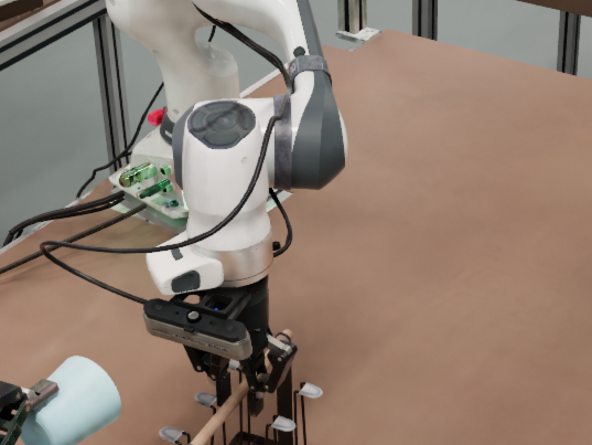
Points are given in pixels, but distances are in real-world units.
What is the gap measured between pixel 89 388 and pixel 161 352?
0.617 m

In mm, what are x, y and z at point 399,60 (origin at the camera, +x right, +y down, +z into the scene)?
(188, -294, 2809)

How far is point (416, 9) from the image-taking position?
128.41 inches

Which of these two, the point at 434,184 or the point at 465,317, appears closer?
the point at 465,317

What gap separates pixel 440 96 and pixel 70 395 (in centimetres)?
137.2

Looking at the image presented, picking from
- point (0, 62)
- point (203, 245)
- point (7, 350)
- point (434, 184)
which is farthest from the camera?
point (0, 62)

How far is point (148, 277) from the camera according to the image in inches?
87.86

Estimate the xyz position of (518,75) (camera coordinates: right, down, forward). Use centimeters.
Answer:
(39.2, -25.8, 273.7)

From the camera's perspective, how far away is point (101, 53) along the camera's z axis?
3318mm

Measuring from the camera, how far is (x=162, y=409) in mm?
1971

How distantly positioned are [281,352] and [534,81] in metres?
1.225

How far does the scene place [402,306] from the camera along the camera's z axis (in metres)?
2.148

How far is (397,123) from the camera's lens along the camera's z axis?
2.605 m

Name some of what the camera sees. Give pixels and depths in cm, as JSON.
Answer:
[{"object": "blue cup", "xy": [78, 384], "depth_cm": 145.6}]

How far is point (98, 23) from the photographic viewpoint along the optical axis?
129.18 inches

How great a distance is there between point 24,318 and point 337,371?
461 millimetres

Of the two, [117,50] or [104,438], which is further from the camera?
[117,50]

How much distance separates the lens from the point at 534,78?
2.723m
